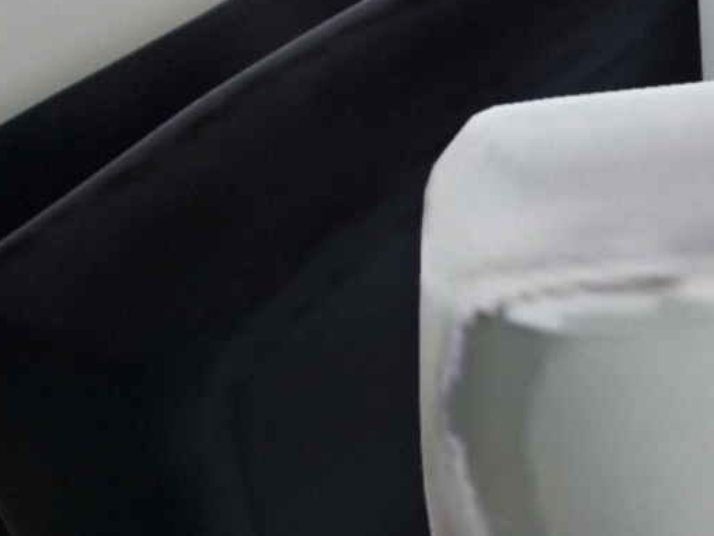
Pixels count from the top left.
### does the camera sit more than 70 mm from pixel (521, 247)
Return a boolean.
True

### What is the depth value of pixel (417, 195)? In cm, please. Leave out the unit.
20.0

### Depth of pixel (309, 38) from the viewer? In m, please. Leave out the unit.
0.205

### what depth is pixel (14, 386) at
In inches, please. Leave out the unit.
6.5

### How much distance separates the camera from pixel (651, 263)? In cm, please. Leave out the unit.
14.8

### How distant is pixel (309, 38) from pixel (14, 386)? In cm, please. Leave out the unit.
6.6

